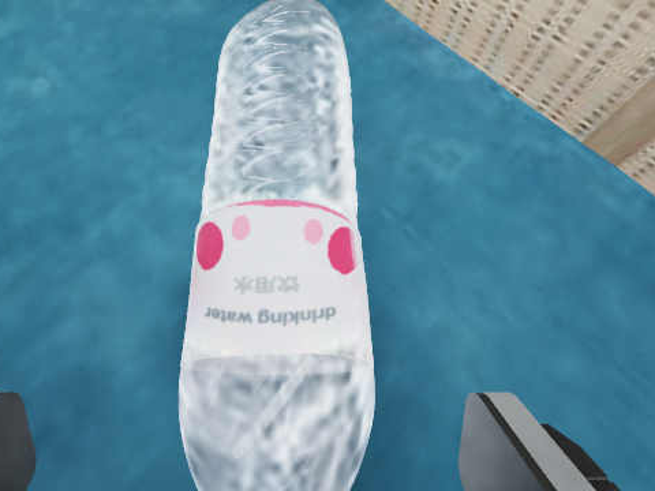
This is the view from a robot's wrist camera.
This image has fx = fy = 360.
Depth estimate for the clear bottle at (284, 353), please. Answer: 3.6 inches
So how far away from us is the point at (21, 445) in this picture? Answer: 2.6 inches
I'd like to know the distance between the point at (288, 333) and the clear bottle at (284, 353). Answer: 0.2 inches
